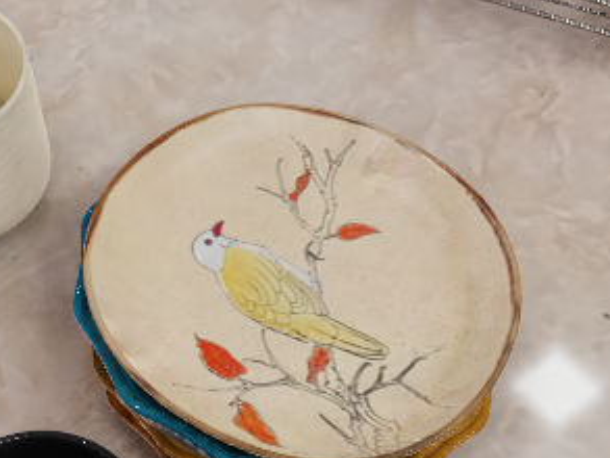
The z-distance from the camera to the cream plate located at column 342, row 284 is 770 millimetres.
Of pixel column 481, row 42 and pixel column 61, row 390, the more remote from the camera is pixel column 481, row 42.
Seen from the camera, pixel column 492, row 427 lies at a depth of 791 millimetres.
